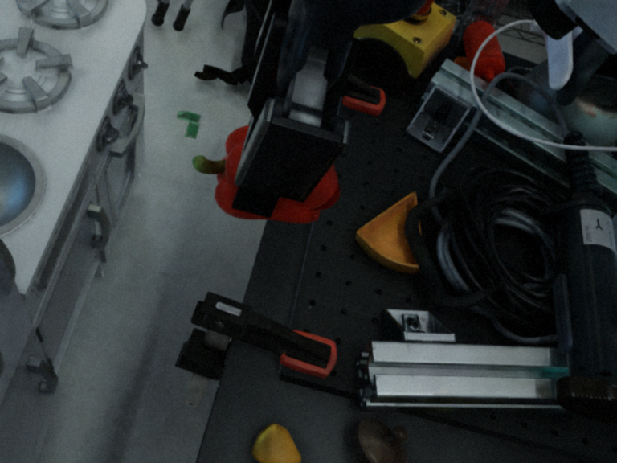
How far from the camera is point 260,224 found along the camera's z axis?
4.511 ft

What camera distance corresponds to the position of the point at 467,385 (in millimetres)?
444

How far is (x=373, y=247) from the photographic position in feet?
1.67

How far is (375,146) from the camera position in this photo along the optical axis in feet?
1.94

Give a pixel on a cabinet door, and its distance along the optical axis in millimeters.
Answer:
[64, 292], 937 millimeters

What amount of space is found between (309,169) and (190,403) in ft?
1.44

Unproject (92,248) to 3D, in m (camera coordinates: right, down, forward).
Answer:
(-0.356, 0.029, 1.050)

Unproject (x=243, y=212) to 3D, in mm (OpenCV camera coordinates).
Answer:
(-34, -10, 333)

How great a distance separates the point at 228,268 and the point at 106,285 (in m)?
0.24

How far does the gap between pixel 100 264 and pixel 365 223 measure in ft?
2.57

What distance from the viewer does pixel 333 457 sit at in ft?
1.48

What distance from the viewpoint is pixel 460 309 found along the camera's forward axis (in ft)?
1.59

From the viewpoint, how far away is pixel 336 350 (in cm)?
46.9

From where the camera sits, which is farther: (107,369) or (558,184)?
(107,369)

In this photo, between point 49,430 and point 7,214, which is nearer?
point 7,214

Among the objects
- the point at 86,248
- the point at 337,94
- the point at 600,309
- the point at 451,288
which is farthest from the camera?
the point at 86,248

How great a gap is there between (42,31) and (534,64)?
691 millimetres

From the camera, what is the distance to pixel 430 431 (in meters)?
0.48
